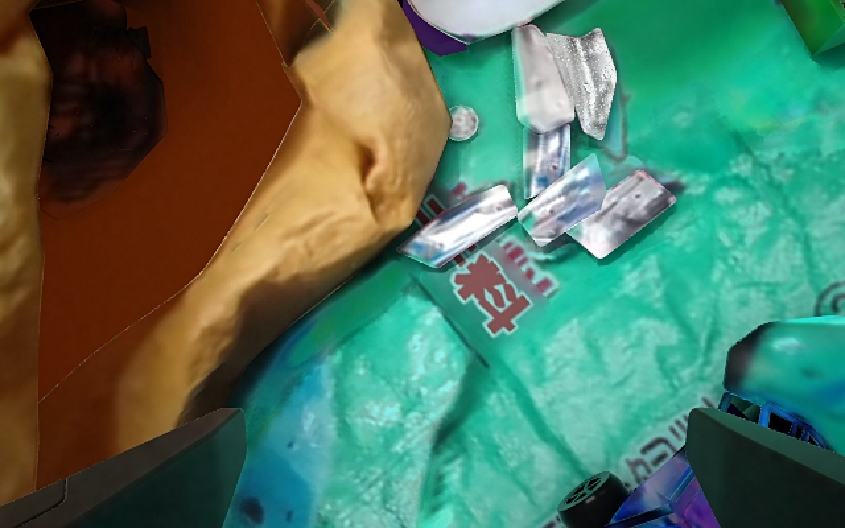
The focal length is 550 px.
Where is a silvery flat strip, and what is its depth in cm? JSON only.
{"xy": [449, 225], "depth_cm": 26.3}
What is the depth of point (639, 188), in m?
0.247
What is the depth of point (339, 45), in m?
0.232
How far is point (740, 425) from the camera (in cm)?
9.4
